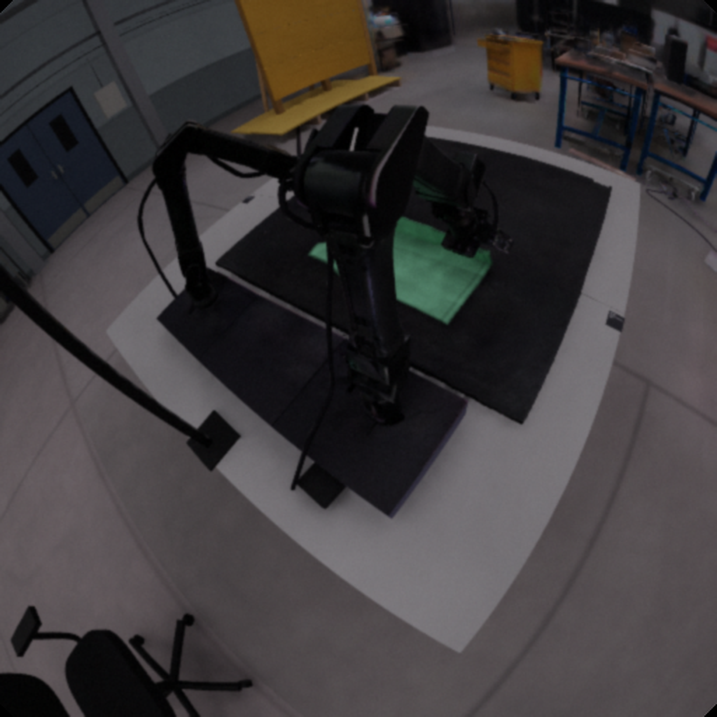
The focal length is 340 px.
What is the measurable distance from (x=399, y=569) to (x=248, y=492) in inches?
12.29

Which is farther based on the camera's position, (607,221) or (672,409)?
(672,409)

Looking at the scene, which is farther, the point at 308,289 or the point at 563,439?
the point at 308,289

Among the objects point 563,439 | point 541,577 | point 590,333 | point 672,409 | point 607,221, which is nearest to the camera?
point 563,439

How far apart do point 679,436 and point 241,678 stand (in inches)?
83.61

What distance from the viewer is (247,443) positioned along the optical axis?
65.5cm

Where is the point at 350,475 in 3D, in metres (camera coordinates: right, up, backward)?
(-0.012, -0.187, -0.528)

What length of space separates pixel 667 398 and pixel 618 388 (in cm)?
29.2

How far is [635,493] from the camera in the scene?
98.4 centimetres

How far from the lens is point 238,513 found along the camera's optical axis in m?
1.296

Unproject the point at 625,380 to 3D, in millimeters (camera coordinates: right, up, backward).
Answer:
(1219, -99, -1238)

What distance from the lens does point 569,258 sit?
2.393 ft

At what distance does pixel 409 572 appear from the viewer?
473mm

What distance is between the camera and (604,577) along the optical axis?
857 millimetres

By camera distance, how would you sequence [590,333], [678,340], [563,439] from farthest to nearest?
[678,340]
[590,333]
[563,439]

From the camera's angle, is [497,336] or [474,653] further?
[474,653]

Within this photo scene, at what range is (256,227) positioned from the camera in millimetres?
1055

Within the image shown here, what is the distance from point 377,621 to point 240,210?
160.6 cm

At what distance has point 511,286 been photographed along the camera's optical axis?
2.351 feet

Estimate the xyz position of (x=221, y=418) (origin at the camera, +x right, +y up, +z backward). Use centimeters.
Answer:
(-29.3, -12.8, -69.0)

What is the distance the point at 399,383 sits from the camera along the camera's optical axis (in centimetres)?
48.1

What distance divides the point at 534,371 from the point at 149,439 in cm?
181.8

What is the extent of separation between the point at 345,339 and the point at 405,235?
0.372 meters
